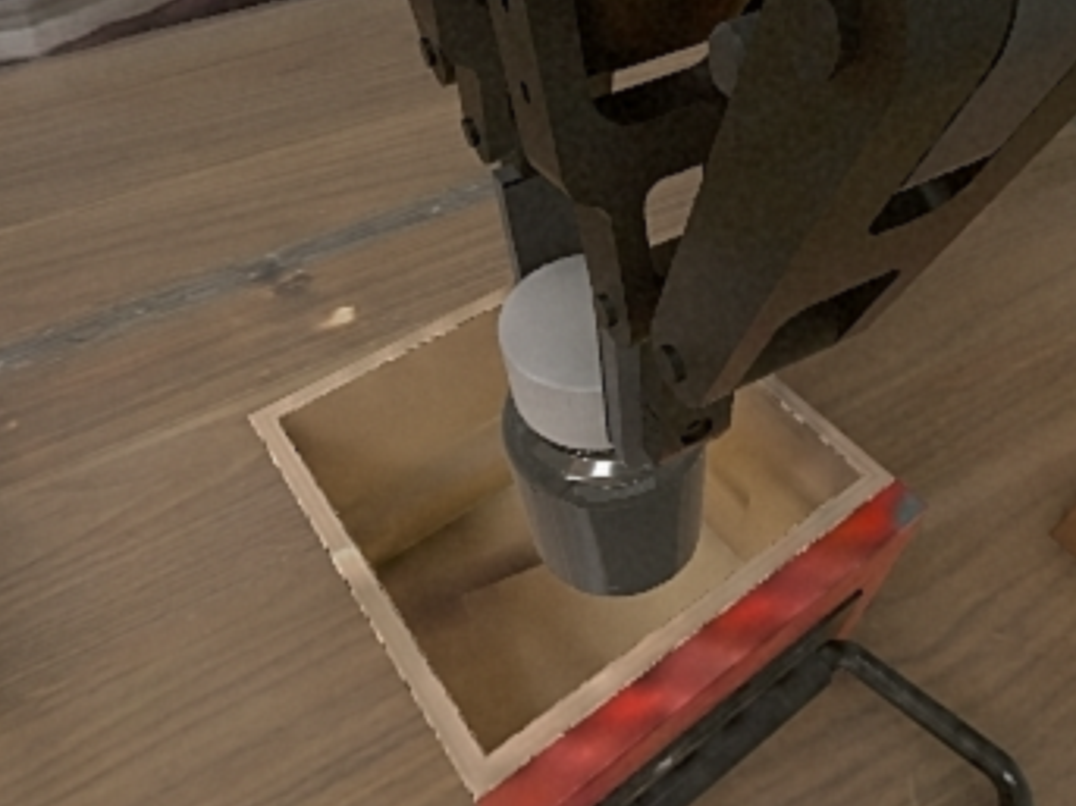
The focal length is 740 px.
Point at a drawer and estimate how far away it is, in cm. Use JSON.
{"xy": [440, 512], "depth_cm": 25.6}
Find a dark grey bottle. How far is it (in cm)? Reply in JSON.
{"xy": [644, 512], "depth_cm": 15.7}
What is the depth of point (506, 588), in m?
0.248
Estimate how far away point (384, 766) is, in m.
0.221
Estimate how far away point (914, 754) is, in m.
0.220
